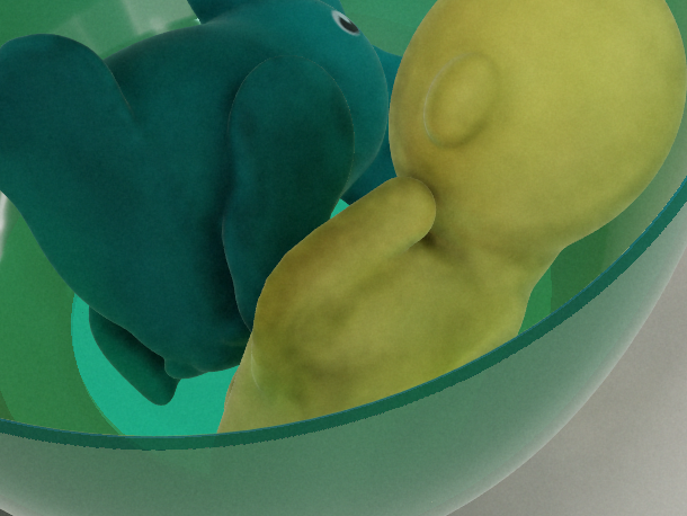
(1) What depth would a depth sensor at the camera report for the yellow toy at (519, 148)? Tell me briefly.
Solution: 39.5 cm, roughly.
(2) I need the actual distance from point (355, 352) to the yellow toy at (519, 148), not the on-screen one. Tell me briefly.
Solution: 3.5 cm
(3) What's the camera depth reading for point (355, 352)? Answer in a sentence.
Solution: That's 39.5 cm.
